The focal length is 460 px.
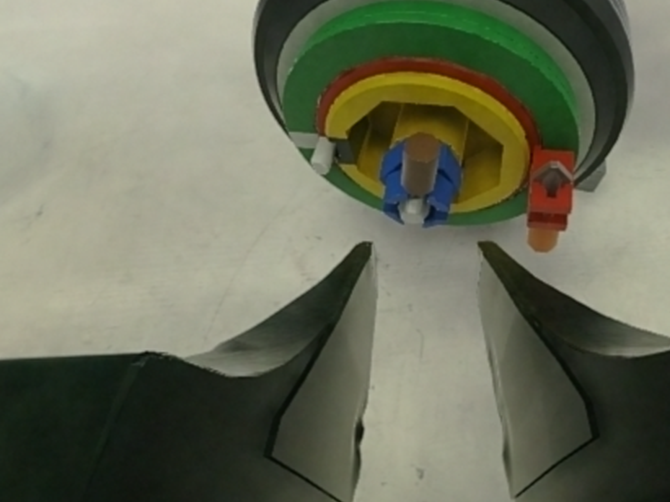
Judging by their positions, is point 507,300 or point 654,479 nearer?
point 654,479

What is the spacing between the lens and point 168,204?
1.181 ft

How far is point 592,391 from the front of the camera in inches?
2.14

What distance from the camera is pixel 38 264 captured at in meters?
0.351

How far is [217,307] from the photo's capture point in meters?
0.318

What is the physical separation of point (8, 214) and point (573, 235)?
0.397m

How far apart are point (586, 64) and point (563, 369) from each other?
123 millimetres

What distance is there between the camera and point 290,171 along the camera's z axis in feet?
1.178

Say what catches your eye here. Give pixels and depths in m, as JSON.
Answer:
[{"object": "linchpin", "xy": [418, 184], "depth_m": 0.156}, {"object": "lock ring", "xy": [532, 132], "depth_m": 0.157}]

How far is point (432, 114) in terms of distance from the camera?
0.175 metres

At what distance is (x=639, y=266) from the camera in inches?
11.15

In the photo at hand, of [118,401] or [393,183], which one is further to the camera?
[393,183]

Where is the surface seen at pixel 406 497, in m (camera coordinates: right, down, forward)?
(0.043, 0.130, 0.253)

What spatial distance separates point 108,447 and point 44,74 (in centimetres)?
49.0

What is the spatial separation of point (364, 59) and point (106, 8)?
1.382 feet

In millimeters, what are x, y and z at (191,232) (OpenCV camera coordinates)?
(-92, -16, 347)

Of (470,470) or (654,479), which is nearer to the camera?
(654,479)

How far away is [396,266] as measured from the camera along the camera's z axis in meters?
0.312
